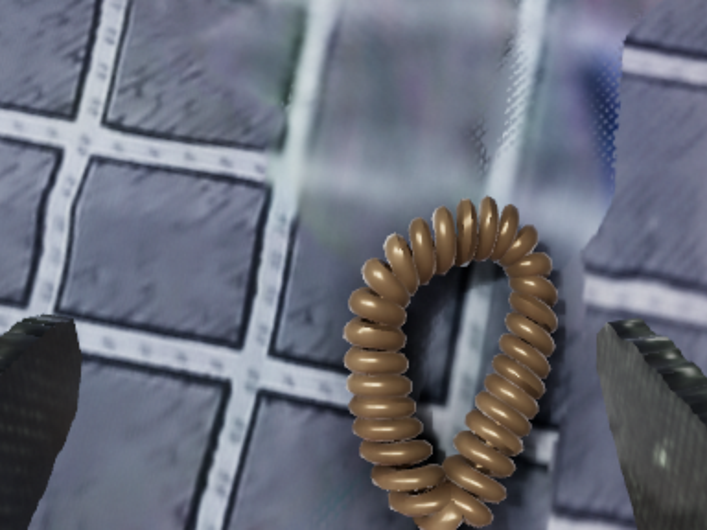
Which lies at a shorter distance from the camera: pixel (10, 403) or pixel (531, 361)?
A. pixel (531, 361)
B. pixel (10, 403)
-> B
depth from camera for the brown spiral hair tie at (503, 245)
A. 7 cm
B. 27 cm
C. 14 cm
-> C
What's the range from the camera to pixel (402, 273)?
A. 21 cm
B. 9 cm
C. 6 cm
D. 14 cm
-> D
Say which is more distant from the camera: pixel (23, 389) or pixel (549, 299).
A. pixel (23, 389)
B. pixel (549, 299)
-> B
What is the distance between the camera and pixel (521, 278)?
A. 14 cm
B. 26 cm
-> A
